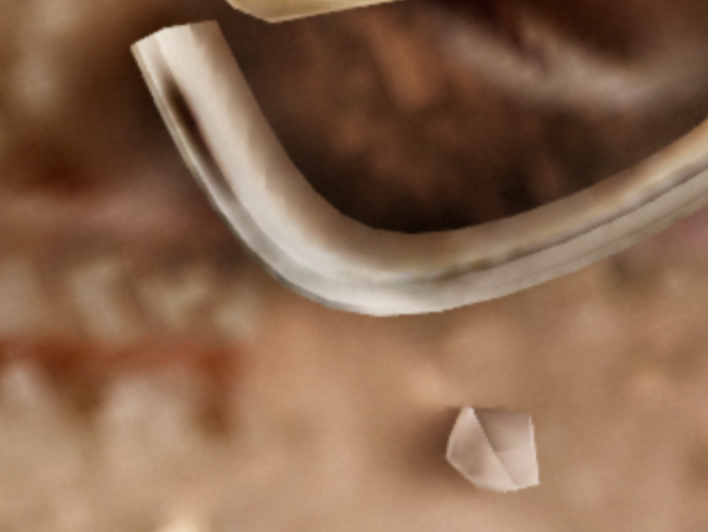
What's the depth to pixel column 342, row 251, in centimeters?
13.3 cm

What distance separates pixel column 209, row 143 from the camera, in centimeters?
12.7 cm

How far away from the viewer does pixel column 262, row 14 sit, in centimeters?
13.3 cm

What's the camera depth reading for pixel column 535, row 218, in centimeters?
13.6 cm

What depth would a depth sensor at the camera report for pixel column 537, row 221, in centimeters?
13.4 cm

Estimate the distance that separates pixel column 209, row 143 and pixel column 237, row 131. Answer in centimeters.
0.7 cm

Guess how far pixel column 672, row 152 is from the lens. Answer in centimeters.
13.4 cm

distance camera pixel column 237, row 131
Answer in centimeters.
13.4 cm

